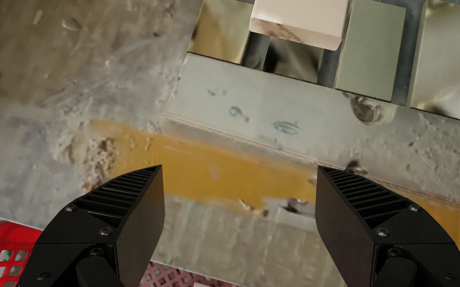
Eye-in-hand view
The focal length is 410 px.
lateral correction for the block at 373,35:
right
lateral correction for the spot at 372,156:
right
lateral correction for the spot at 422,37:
right
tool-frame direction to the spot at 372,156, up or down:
down
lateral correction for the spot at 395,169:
right
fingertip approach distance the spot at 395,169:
13.3 cm
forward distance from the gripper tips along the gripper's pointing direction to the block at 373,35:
19.6 cm
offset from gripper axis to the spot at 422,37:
right 16.0 cm, then up 5.4 cm
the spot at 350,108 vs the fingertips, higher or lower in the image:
higher
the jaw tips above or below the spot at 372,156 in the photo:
below
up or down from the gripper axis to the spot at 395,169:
down
